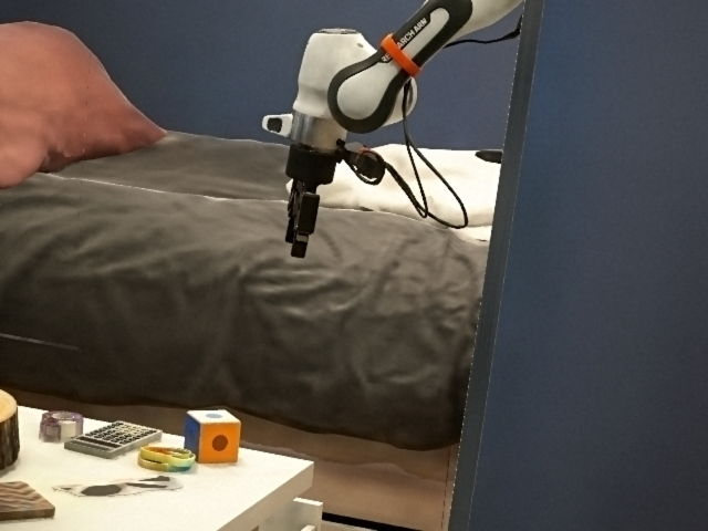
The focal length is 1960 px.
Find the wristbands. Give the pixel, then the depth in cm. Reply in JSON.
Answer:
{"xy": [186, 460], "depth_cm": 247.5}

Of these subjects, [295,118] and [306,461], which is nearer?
[306,461]

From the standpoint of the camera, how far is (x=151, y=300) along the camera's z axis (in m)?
3.899

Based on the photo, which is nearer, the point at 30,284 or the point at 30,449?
the point at 30,449

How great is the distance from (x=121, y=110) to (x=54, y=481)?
234.3cm

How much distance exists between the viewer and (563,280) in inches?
77.21

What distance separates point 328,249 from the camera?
390.7 centimetres

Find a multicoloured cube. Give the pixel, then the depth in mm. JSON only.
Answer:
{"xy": [216, 439], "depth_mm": 2521}

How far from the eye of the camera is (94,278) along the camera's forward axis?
395.1cm

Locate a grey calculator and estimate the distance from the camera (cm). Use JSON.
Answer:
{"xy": [103, 440], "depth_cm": 254.8}

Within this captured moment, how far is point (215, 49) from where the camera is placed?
15.926 feet

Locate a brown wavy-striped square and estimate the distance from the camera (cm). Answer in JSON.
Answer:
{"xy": [16, 500], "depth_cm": 227.0}

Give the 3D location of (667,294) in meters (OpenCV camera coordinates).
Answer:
(0.311, 0.029, 1.941)

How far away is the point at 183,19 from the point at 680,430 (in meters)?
3.128

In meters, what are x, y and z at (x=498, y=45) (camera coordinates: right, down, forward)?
(0.344, -0.523, 4.670)

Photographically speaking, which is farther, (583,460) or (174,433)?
(174,433)

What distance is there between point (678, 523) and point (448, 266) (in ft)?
6.442

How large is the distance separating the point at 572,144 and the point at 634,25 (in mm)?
134

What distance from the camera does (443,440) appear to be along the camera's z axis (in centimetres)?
373.4

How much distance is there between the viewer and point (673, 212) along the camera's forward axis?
1947 millimetres

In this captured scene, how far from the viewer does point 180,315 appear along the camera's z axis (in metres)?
3.871
